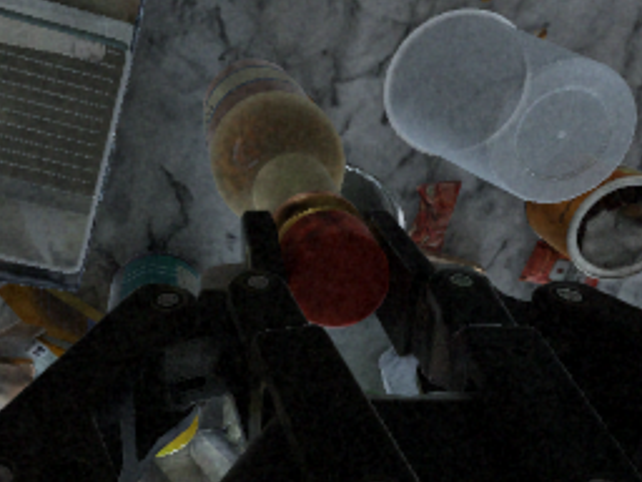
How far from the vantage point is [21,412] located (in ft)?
0.273

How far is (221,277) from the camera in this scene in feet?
0.444

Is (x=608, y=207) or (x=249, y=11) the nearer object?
(x=249, y=11)

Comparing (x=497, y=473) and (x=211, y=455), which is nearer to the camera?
(x=497, y=473)

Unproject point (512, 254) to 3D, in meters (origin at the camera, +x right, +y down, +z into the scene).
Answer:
(0.160, 0.009, 0.585)

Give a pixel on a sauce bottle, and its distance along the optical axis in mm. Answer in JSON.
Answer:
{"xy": [302, 146], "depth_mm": 195}

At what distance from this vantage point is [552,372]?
3.95 inches

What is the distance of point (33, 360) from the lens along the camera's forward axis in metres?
0.437

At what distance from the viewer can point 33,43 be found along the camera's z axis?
15.41 inches

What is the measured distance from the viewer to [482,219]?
563 millimetres

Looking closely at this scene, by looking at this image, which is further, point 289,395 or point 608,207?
point 608,207

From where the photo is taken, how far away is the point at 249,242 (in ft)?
0.481

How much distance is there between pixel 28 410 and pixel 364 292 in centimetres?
8.2

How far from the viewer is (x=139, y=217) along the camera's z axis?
19.30 inches

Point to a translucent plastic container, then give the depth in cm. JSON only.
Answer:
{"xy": [540, 109], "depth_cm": 37.4}

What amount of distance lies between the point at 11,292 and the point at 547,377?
17.84 inches

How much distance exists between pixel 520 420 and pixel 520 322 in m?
0.043

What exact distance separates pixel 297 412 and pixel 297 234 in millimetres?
66

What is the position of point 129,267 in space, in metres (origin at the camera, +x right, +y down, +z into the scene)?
(-0.156, 0.022, 0.486)
